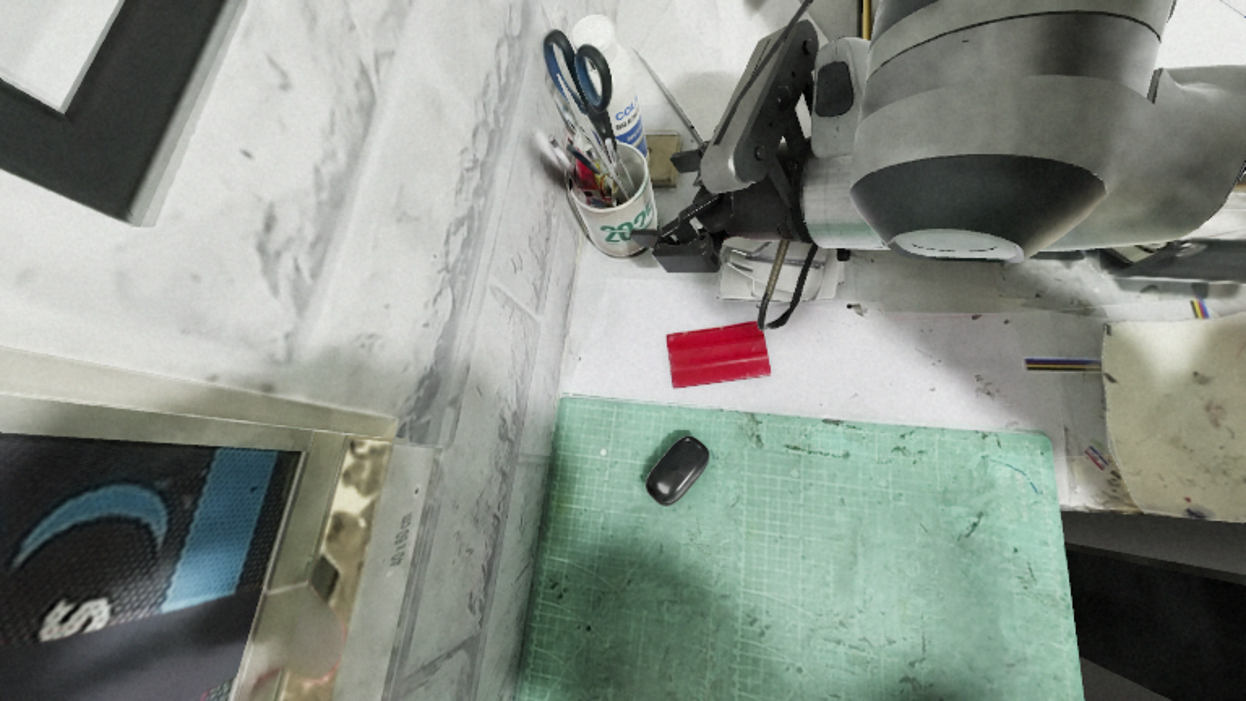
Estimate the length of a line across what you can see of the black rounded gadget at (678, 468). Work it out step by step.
Actual span ≈ 6.9 cm
Edge pixels: (653, 498), (701, 443)
Span in pixels = √((701 - 653)² + (498 - 443)²) = 73 px
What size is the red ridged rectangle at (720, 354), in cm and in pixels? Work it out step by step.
Actual span ≈ 10.4 cm
Edge pixels: (668, 362), (767, 347)
Span in pixels = √((767 - 668)² + (362 - 347)²) = 100 px
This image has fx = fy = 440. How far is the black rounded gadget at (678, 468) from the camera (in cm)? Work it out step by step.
Depth = focal length × actual span / span in pixels = 440 × 6.9 / 73 = 41.6 cm
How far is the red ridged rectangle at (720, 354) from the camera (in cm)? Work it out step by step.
Depth = focal length × actual span / span in pixels = 440 × 10.4 / 100 = 45.8 cm
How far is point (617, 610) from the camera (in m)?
0.419
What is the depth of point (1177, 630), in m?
0.458
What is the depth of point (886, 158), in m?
0.180
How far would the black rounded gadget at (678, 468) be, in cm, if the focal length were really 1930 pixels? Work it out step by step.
Depth = focal length × actual span / span in pixels = 1930 × 6.9 / 73 = 182.4 cm
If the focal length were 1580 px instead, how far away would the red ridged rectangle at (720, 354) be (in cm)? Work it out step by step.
Depth = focal length × actual span / span in pixels = 1580 × 10.4 / 100 = 164.3 cm
